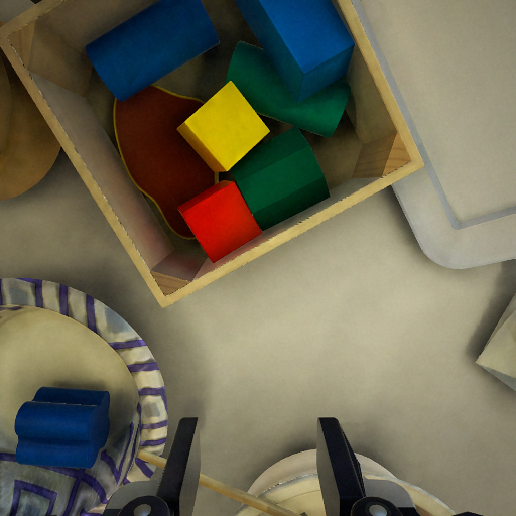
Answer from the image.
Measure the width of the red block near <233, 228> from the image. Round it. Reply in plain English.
The real width of the red block near <233, 228> is roughly 3 centimetres.
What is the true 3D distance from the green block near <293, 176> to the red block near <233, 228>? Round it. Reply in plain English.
The distance from the green block near <293, 176> to the red block near <233, 228> is 4 centimetres.
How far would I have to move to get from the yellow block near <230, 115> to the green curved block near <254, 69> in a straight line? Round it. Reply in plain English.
Taking depth into account, the yellow block near <230, 115> and the green curved block near <254, 69> are 3 centimetres apart.
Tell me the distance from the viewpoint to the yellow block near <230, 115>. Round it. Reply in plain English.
From where the picture was taken, the yellow block near <230, 115> is about 18 centimetres away.
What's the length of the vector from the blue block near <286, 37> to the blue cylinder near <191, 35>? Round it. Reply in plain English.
The straight-line distance between the blue block near <286, 37> and the blue cylinder near <191, 35> is 5 centimetres.
